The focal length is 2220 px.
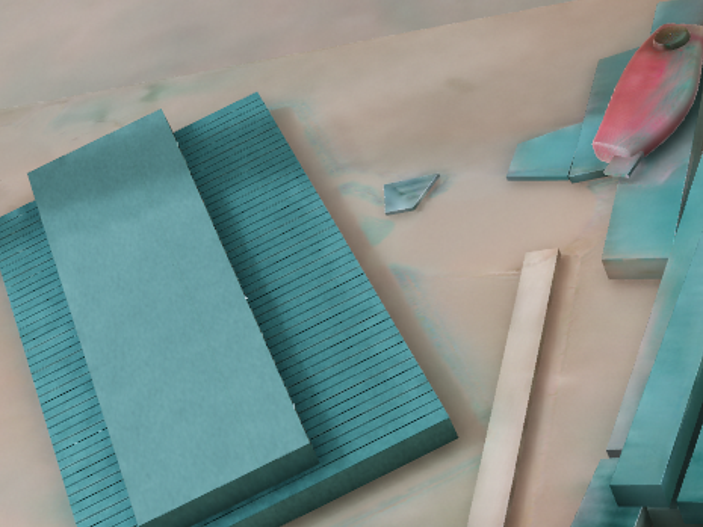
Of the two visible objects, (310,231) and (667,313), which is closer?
(667,313)

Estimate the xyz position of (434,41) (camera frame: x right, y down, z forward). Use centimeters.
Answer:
(5.6, -15.1, 151.3)

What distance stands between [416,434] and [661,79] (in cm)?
28.8

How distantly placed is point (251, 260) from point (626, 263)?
24.8 cm

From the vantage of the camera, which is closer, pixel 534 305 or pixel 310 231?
pixel 534 305

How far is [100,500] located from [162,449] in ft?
0.156

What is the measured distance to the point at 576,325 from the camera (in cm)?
123.2

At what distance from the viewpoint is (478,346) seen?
49.14 inches

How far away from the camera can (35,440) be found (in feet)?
4.357

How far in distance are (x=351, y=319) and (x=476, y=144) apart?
180 millimetres

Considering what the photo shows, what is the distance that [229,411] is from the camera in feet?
4.032

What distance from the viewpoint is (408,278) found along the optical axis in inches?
51.94

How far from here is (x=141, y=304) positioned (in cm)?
133.8

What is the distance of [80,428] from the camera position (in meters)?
1.293

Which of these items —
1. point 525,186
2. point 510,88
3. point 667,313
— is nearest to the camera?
point 667,313

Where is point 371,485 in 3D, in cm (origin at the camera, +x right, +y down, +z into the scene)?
(1.1, 11.9, 119.1)

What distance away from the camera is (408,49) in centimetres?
151.7
